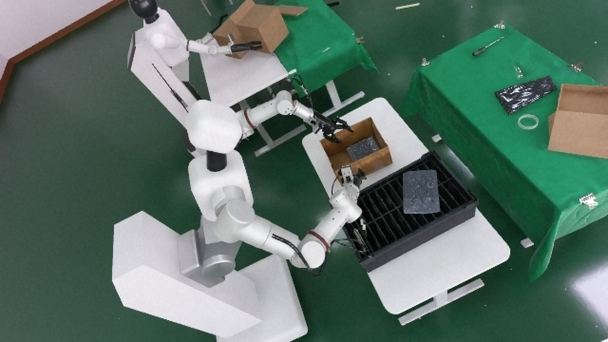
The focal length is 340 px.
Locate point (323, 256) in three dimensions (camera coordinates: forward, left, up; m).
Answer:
(1.198, -0.068, -0.295)

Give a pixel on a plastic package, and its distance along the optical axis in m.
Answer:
(415, 186), 1.580 m

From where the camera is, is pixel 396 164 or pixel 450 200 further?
pixel 396 164

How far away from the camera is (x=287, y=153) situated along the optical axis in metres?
3.170

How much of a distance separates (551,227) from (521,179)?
0.827 ft

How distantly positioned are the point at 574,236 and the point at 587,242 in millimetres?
69

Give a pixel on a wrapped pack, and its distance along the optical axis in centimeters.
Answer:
(542,85), 184.4 centimeters

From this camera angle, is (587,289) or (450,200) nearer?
(450,200)

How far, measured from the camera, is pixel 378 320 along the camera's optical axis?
7.071 feet

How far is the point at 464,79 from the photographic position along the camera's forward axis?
2.062 metres

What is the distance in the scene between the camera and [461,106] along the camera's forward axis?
1.962 meters

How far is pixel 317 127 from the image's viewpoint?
1605 mm

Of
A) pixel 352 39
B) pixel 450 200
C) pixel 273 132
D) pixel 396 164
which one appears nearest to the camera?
pixel 450 200

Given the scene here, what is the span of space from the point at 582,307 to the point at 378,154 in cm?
139.6

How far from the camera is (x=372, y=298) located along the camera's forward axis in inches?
88.07

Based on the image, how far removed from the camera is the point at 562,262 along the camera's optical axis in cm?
200.6

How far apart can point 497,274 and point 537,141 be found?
860 mm

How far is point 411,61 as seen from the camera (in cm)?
329.8

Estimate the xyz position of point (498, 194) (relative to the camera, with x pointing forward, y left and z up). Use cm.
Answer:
(196.7, -110.8, -13.3)
